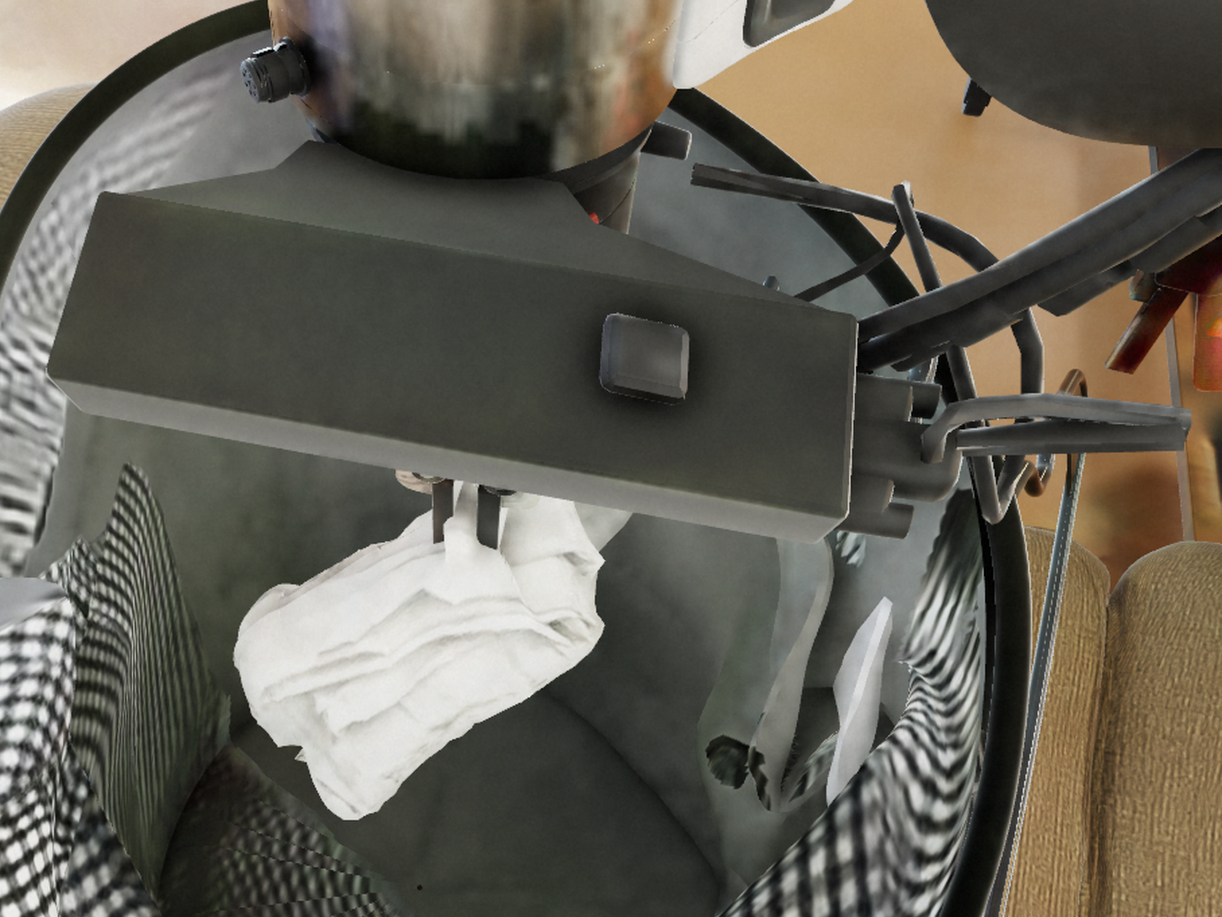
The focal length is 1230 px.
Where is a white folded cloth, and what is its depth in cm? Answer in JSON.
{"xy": [338, 675], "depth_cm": 40.6}
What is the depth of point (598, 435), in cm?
20.8
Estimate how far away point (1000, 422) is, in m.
1.515
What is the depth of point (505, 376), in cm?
21.1
